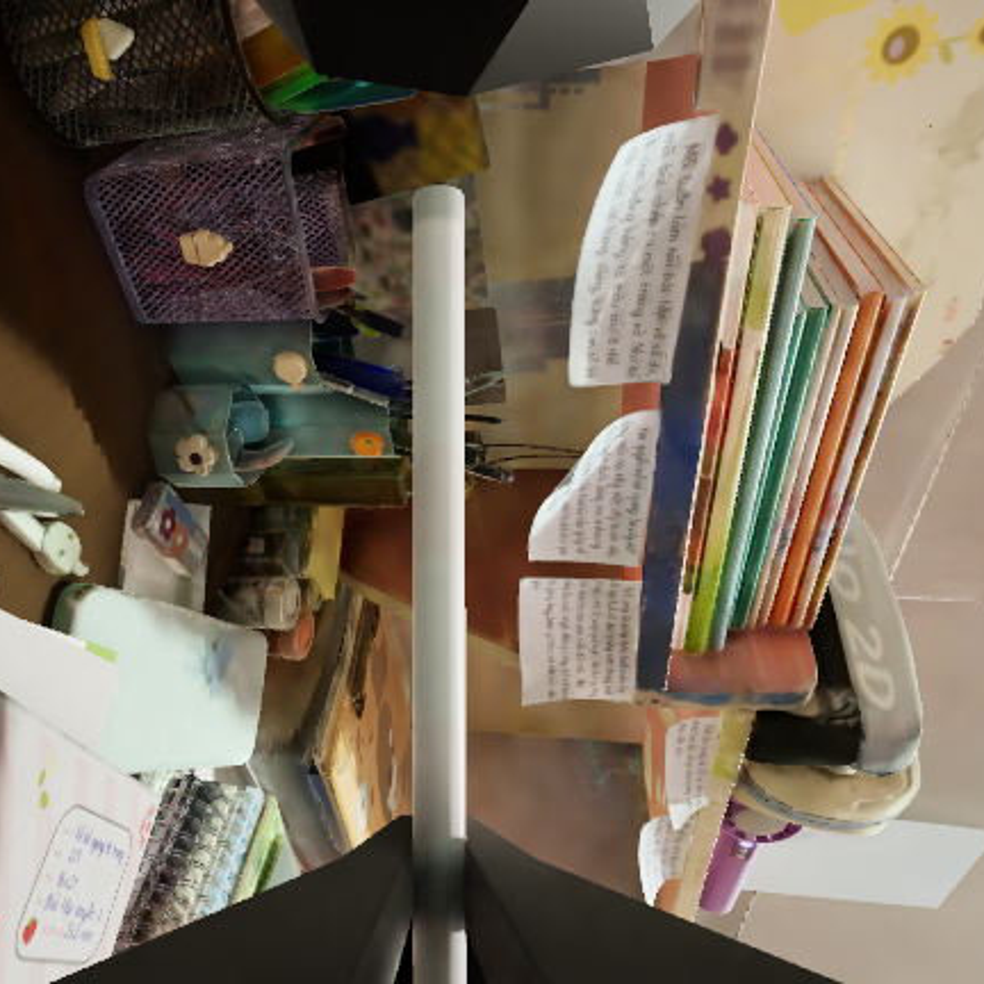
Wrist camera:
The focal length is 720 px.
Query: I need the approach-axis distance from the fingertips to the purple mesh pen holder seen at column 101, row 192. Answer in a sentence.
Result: The along-axis distance from the fingertips to the purple mesh pen holder seen at column 101, row 192 works out to 22.9 centimeters.
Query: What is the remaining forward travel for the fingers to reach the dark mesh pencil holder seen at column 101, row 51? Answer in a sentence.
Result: The approach depth from the fingertips to the dark mesh pencil holder seen at column 101, row 51 is about 17.3 centimeters.
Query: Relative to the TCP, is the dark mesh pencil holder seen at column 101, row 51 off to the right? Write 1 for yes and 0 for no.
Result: 0
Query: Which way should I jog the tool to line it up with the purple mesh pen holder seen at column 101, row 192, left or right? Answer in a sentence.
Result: With the gripper as reference, the purple mesh pen holder seen at column 101, row 192 sits to the left.
